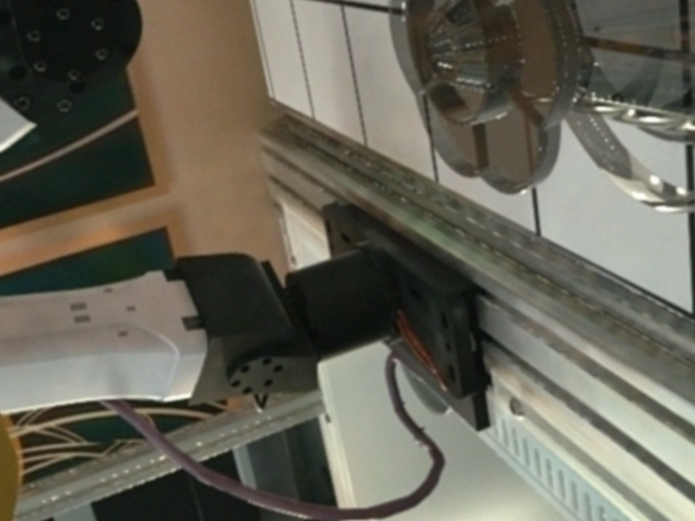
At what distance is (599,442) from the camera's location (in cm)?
43.5

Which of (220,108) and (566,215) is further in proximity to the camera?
(220,108)

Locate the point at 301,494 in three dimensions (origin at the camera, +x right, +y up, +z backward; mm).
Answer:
(-82, -407, -1559)

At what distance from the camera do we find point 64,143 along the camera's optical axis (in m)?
0.788

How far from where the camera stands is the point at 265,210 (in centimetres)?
88.6

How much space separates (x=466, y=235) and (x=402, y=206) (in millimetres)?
92

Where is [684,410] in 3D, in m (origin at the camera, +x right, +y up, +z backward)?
(0.134, -0.059, -0.364)

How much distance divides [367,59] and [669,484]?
29.6 cm

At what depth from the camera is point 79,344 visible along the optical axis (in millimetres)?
464

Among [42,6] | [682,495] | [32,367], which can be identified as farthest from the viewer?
[32,367]

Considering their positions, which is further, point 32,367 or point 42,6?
point 32,367

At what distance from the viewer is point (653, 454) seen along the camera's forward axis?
1.296 ft

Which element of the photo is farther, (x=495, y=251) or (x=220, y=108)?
(x=220, y=108)

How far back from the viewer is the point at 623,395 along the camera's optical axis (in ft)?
1.320

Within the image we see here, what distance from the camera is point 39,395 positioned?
472mm

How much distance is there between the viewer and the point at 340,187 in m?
0.672

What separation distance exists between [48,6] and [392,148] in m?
0.291

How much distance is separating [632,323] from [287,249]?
1.725ft

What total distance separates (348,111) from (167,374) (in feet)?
0.735

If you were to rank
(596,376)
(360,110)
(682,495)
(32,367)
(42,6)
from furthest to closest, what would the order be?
(360,110), (32,367), (596,376), (682,495), (42,6)

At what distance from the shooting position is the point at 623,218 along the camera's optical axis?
35.8 cm

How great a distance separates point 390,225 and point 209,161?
0.307 m

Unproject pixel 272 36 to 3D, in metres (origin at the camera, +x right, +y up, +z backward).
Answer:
(-0.062, 0.185, -0.712)
